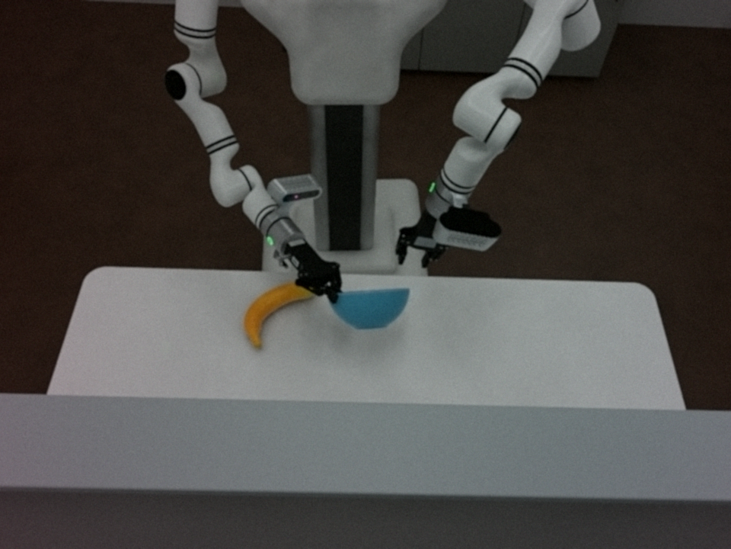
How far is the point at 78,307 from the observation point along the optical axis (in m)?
1.385

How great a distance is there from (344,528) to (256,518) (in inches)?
3.07

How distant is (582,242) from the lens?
2.482 metres

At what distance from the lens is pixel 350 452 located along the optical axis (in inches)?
20.50

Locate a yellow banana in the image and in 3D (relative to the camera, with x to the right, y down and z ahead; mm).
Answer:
(273,294), at (-183, 40, 1364)

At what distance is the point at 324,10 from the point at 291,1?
57 millimetres

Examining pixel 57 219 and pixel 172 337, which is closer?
pixel 172 337

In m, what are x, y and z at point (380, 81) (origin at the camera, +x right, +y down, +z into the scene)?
(0.028, -0.365, 1.287)

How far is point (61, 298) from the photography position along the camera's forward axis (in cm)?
229.0

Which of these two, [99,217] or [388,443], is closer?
[388,443]

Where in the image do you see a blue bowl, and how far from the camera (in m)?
(352,310), 1.148 m

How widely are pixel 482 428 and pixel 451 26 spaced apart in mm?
2546

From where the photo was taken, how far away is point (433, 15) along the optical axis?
1213 millimetres

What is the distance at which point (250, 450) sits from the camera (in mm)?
520

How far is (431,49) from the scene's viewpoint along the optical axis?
2.885 metres

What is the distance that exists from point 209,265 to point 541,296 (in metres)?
1.329

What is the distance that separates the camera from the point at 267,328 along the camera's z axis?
1.366m

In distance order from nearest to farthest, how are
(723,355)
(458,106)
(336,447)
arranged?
1. (336,447)
2. (458,106)
3. (723,355)

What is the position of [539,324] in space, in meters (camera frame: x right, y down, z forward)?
(0.358, 0.103, 1.384)
